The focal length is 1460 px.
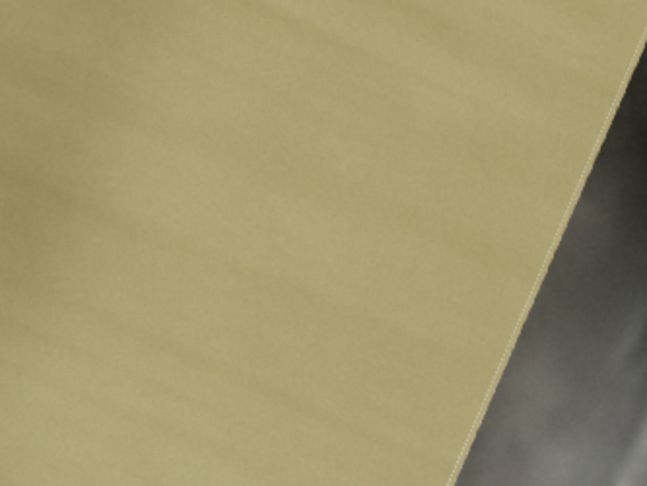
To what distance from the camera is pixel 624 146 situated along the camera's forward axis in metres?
0.995

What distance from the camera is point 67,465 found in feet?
0.842

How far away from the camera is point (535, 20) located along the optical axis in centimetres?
25.2

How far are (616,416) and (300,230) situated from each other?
782 mm

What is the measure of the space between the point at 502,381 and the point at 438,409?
0.758 m

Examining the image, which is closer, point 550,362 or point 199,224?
point 199,224

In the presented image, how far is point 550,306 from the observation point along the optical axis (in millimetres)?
999

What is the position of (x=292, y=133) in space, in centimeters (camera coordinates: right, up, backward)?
(-0.5, 1.9, -25.4)

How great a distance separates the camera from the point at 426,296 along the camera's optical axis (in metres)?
0.253

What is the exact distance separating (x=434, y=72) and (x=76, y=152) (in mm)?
64

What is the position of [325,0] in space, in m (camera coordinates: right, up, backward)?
(0.000, 0.042, -0.253)

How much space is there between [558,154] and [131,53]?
7.6 cm

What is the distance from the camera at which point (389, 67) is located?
253mm

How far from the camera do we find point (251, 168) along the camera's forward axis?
0.834 ft

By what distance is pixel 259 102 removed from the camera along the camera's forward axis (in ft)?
0.833

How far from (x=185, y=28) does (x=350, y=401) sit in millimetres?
71

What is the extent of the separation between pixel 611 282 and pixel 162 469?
77.5 cm

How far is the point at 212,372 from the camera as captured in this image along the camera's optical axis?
0.837 ft

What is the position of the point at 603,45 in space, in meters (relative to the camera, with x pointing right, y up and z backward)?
(0.049, 0.034, -0.251)
